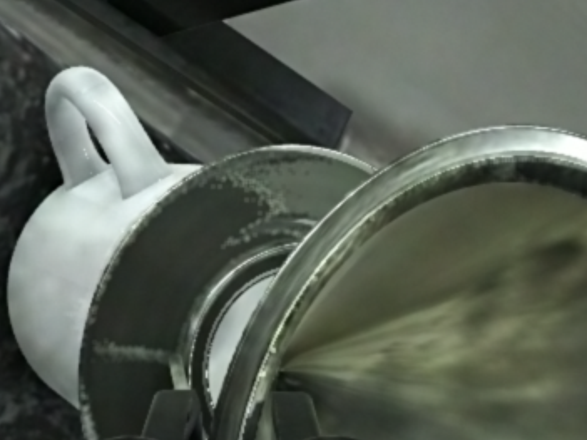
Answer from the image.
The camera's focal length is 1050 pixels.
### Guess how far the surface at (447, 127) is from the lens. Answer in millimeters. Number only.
1479

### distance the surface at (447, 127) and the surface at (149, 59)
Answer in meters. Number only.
0.474

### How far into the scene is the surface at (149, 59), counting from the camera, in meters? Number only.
1.206

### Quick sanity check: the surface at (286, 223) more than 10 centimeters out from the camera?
yes

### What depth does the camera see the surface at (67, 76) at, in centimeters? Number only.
25.7

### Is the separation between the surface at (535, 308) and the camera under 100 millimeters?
no

